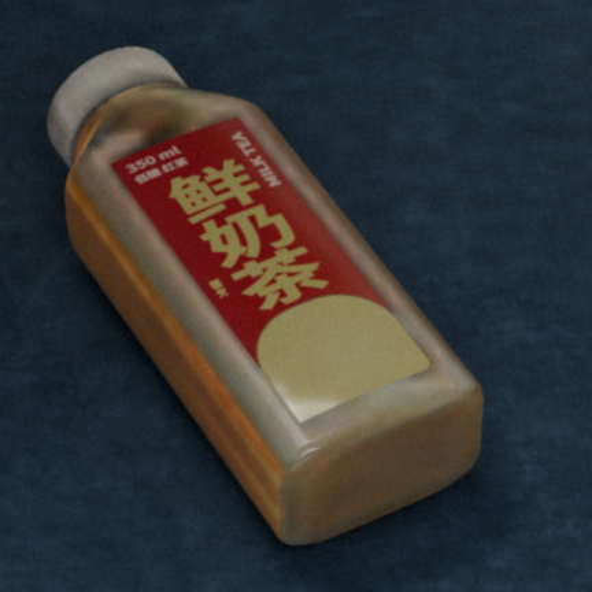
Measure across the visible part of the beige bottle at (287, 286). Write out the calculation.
Real size ≈ 6.5 cm
Edges: (163, 375), (360, 235)
Size in the image = √((360 − 163)² + (375 − 235)²) = 242 px
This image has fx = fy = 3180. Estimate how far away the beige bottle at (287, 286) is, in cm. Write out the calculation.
Distance from the camera = focal length × real size / size in the image = 3180 × 6.5 / 242 = 85.4 cm
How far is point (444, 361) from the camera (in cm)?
83.1
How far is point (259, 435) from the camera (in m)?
0.816
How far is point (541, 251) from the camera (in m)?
0.915
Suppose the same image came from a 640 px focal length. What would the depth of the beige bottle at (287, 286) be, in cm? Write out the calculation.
Distance from the camera = focal length × real size / size in the image = 640 × 6.5 / 242 = 17.2 cm
